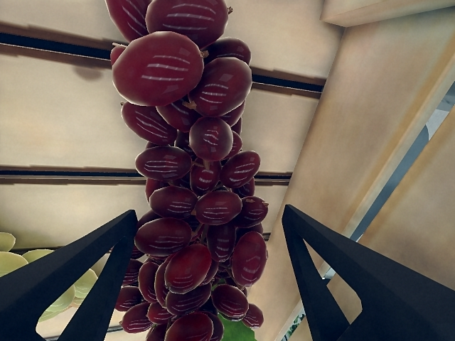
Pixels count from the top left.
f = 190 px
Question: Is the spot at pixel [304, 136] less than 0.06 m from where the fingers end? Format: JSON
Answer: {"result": false}

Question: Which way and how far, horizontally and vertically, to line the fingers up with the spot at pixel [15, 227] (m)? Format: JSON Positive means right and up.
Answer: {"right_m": -0.14, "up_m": -0.02}

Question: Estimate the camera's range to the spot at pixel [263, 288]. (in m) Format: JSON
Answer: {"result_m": 0.21}

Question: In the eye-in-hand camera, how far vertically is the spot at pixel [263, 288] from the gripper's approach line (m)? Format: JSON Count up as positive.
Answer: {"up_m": -0.14}

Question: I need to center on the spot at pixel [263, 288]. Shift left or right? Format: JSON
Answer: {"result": "right"}

